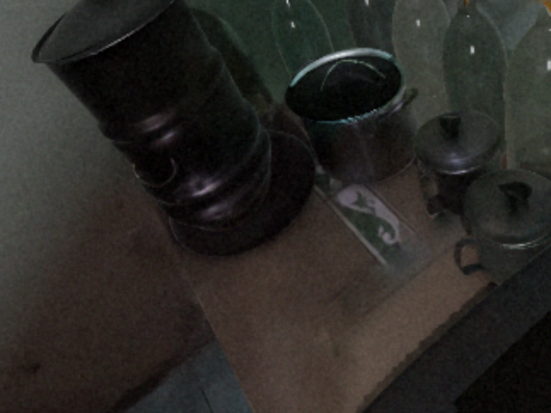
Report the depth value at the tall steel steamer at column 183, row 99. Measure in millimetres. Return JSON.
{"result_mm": 673}
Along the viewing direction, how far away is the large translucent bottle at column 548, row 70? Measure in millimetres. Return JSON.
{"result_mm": 494}
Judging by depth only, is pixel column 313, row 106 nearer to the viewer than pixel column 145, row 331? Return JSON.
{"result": true}
